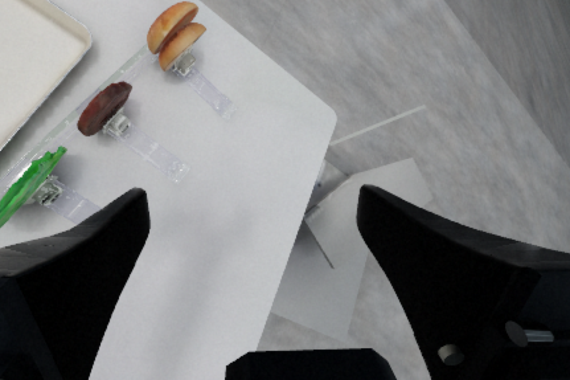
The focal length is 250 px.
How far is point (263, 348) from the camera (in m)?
1.260
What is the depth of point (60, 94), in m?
0.360
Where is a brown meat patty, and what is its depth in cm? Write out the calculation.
Location: (93, 114)
Edges: (80, 131), (126, 82)
Apparent span = sqrt((126 - 80)**2 + (131 - 82)**2) = 67 px
Real span ~ 8.3 cm
Depth = focal length * real span / apparent span = 250 * 8.3 / 67 = 31.0 cm
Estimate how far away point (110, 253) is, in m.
0.091
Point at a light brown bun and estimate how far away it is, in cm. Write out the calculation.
Location: (169, 54)
Edges: (160, 64), (198, 22)
Apparent span = sqrt((198 - 160)**2 + (64 - 22)**2) = 57 px
Real span ~ 8.3 cm
Depth = focal length * real span / apparent span = 250 * 8.3 / 57 = 36.4 cm
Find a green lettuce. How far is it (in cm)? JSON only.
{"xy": [37, 176], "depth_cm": 26.2}
